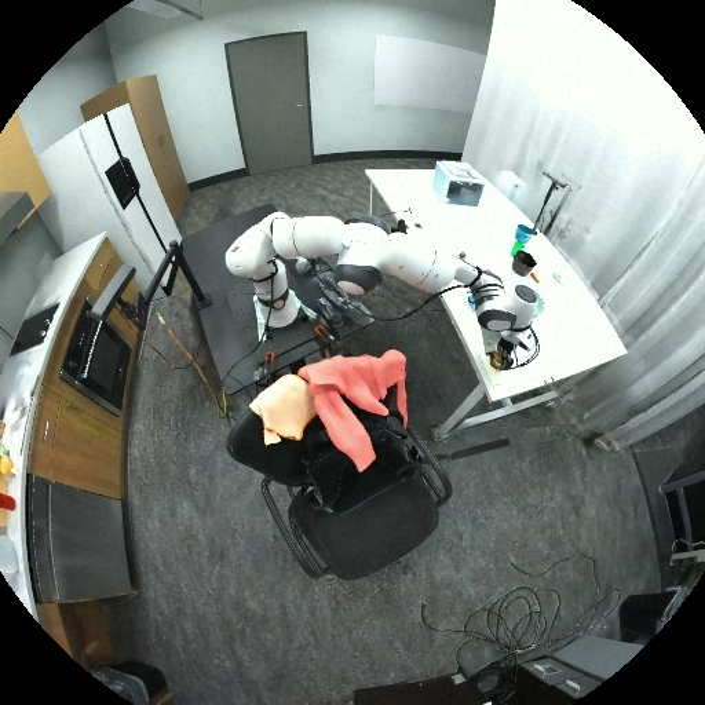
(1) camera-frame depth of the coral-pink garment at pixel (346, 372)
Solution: It's 29.7in away.
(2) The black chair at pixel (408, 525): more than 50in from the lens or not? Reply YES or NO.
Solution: NO.
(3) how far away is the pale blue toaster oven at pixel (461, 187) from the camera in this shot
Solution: I'd estimate 56.7in.
